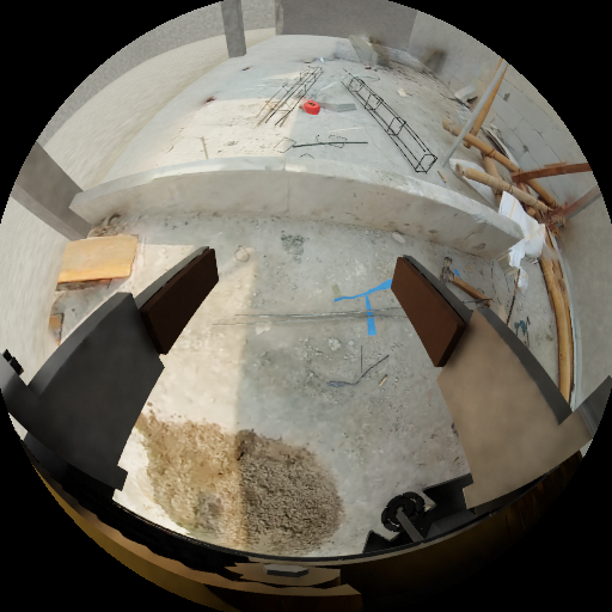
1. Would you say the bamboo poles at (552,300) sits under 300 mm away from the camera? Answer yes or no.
No
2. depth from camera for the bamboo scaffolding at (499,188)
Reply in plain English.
Measured from the camera, the bamboo scaffolding at (499,188) is 619 mm away.
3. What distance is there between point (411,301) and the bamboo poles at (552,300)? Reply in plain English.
Measured point to point, point (411,301) and the bamboo poles at (552,300) are 1310 mm apart.
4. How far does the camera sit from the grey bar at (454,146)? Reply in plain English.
The grey bar at (454,146) lies at roughly 646 mm from the camera.
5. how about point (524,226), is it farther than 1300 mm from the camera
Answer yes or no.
No
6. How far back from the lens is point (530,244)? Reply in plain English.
The distance between the lens and point (530,244) is 618 mm.
